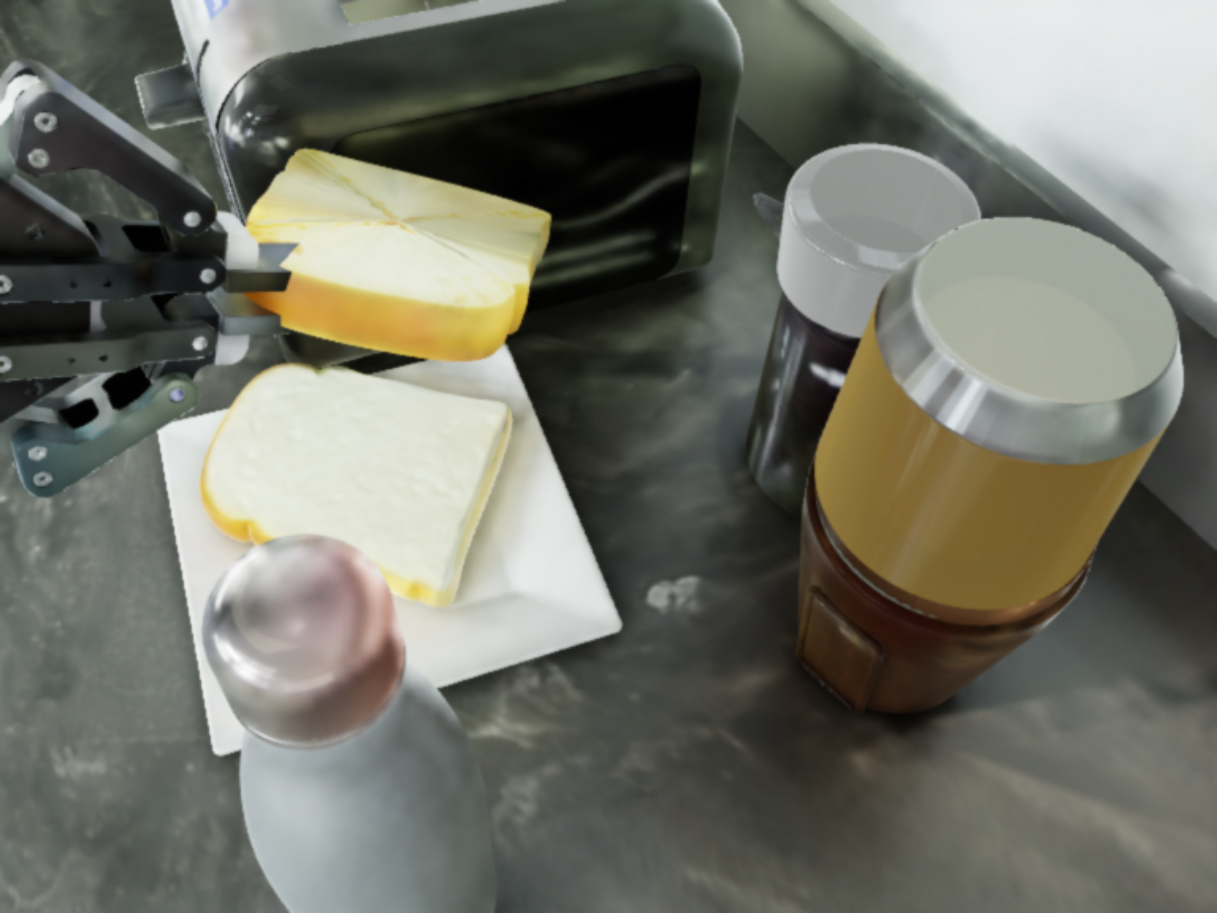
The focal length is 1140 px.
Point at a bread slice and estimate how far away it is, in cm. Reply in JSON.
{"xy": [396, 255], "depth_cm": 39.2}
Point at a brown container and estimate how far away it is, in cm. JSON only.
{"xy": [907, 666], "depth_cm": 45.5}
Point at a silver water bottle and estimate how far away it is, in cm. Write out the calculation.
Position in the image: (374, 748)
Endpoints: (240, 759), (451, 709)
Apparent size = √((451 - 240)² + (759 - 709)²) = 217 px
True size ≈ 5.6 cm
Depth = focal length × true size / apparent size = 1140 × 5.6 / 217 = 29.4 cm
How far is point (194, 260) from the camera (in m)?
0.339
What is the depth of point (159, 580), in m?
0.542
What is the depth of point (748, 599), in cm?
54.9
